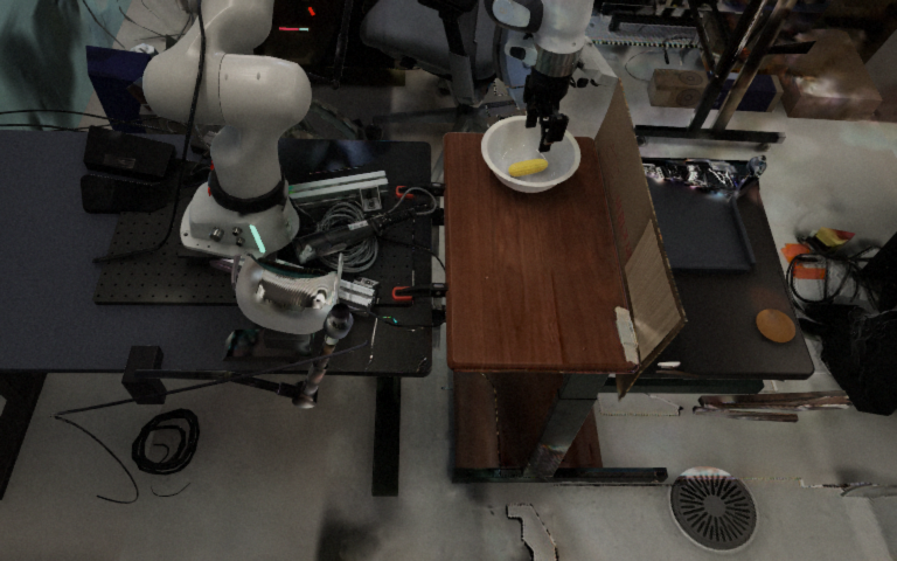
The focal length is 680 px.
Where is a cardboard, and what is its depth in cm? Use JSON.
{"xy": [649, 257], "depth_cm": 123.2}
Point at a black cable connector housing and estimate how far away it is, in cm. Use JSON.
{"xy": [325, 241], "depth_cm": 132.0}
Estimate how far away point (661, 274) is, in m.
1.178
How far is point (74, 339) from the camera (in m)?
1.241
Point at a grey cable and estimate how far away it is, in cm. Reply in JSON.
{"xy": [360, 255], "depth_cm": 136.4}
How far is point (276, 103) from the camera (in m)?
1.039
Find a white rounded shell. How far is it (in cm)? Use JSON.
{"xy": [258, 295], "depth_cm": 112.9}
